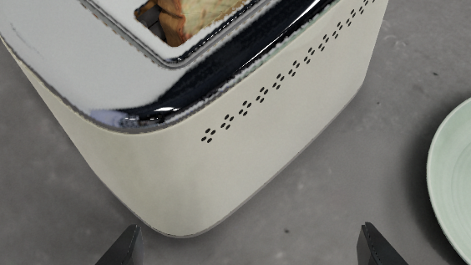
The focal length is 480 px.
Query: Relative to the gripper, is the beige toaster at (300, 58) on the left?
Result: No
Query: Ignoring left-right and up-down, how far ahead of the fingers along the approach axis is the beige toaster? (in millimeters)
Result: 158
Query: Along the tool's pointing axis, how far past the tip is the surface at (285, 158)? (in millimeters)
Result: 199
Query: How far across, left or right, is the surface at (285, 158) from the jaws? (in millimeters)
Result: right 31
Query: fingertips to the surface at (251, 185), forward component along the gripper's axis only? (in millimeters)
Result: 174
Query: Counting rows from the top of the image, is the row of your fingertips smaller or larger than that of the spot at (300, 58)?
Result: Larger
